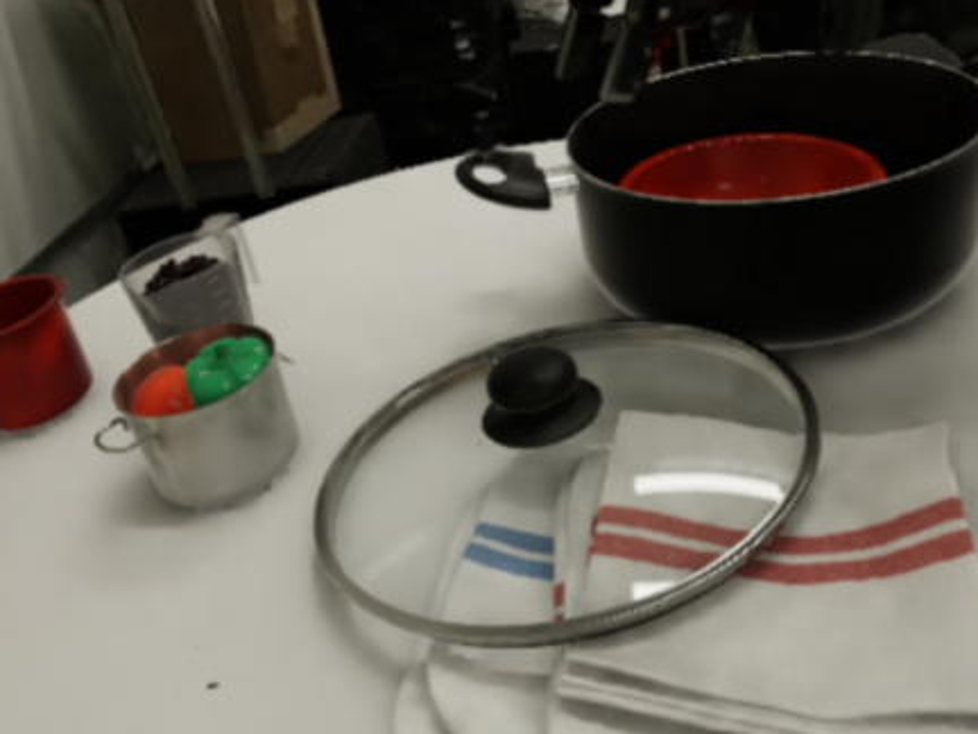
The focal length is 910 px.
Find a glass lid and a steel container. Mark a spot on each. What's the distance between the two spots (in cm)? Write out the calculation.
Glass lid: at (438, 497), depth ≈ 41.5 cm
Steel container: at (189, 451), depth ≈ 48.8 cm
Offset in the image plane ≈ 13.2 cm
Depth offset = 48.8 − 41.5 = 7.3 cm
Distance = √(offset in the image plane² + depth offset²) = √(13.2² + 7.3²) = 15.1 cm
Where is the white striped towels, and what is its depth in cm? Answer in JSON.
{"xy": [743, 714], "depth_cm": 29.4}
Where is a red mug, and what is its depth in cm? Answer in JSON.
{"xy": [39, 379], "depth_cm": 61.0}
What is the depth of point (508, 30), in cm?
194.1
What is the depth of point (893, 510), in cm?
34.7
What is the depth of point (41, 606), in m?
0.469
